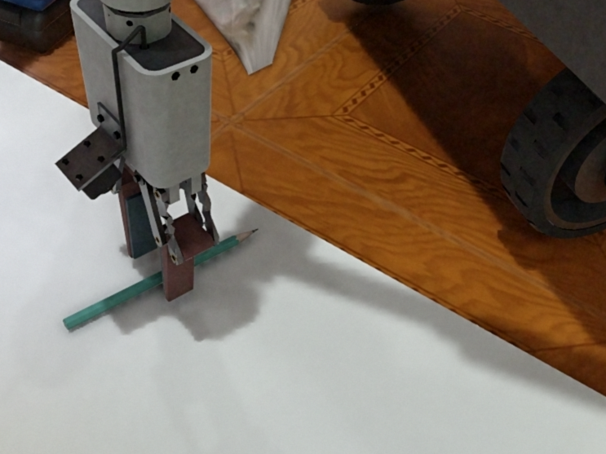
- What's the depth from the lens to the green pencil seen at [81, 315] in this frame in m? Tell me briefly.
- Depth: 0.552 meters.
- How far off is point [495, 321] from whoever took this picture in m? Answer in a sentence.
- It's roughly 0.611 meters from the lens.
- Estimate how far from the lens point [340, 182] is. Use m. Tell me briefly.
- Estimated at 0.706 meters.
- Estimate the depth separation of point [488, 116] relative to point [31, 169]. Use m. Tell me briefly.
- By about 0.130 meters.
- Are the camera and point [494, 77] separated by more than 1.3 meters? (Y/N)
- N
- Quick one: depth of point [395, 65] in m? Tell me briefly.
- Looks like 0.835 meters.
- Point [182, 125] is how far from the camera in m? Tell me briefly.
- Close to 0.440 meters.
